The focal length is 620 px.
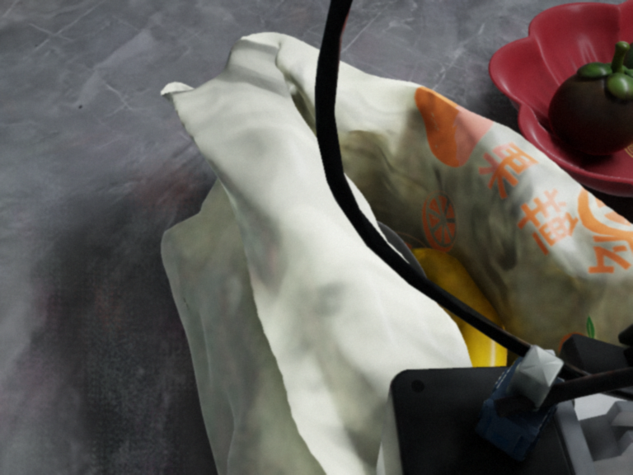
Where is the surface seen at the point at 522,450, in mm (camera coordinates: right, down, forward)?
(37, 38, 111)

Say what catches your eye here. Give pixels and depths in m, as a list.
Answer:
- mangosteen [593, 118]: 0.389 m

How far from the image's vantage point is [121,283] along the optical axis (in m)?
0.372

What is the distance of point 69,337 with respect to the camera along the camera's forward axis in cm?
34.6

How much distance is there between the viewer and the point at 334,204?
0.811ft

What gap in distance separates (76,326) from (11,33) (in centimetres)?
38.3

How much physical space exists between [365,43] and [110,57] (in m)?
0.230

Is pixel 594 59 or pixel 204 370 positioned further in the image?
pixel 594 59

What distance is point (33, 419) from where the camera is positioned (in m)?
0.312

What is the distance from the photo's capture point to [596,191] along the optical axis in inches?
15.97

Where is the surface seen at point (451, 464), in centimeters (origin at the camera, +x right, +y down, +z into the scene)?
(2.5, 4.2, 11.5)

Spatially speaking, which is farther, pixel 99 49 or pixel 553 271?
pixel 99 49

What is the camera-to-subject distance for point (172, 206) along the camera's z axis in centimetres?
41.7

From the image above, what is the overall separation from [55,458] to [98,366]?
51 mm

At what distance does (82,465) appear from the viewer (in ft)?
0.965

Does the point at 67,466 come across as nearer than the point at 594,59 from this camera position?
Yes

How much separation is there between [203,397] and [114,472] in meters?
0.063

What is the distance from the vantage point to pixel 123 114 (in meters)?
0.495
